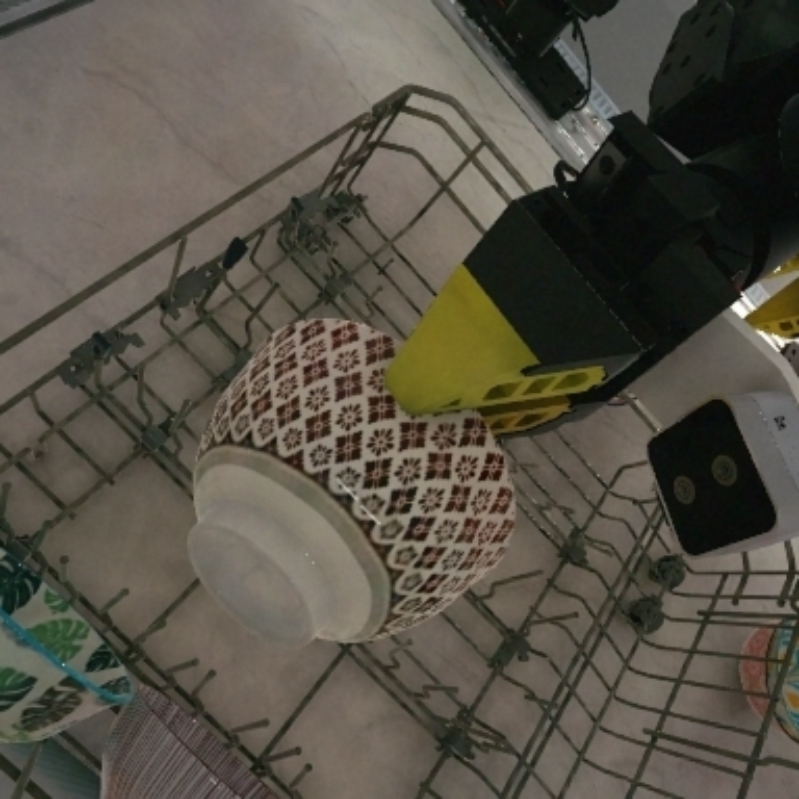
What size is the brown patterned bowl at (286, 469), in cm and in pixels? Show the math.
Real size: about 9.5 cm
Edge pixels: (222, 396), (452, 601)
Size in the image = sqrt((452 - 222)^2 + (601 - 396)^2) = 308 px
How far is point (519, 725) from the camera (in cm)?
50.6
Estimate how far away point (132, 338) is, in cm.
36.7
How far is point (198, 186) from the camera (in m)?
0.50
